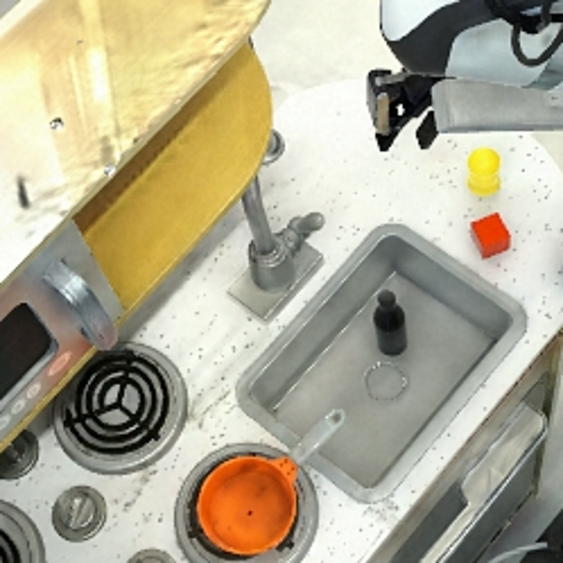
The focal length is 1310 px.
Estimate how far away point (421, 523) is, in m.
1.29
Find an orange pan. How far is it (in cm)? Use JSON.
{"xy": [249, 525], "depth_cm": 118.7}
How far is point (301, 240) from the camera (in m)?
1.28
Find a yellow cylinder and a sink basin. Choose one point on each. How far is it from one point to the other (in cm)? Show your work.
Yellow cylinder: at (480, 172), depth ≈ 129.1 cm
Sink basin: at (473, 326), depth ≈ 133.6 cm
Difference across the image ≈ 15.5 cm
Depth difference = 133.6 - 129.1 = 4.5 cm
Total distance = √(difference across the image² + depth difference²) = √(15.5² + 4.5²) = 16.1 cm
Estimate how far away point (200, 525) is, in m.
1.21
